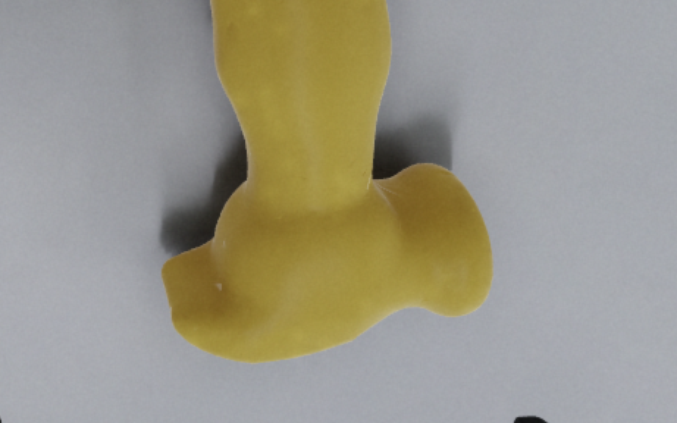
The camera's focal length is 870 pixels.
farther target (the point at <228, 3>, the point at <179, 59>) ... the point at <179, 59>
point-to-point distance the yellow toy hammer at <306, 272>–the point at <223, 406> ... 0.09 m
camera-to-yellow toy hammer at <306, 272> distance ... 0.19 m
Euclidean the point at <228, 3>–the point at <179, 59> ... 0.03 m
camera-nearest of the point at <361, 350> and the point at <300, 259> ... the point at <300, 259>
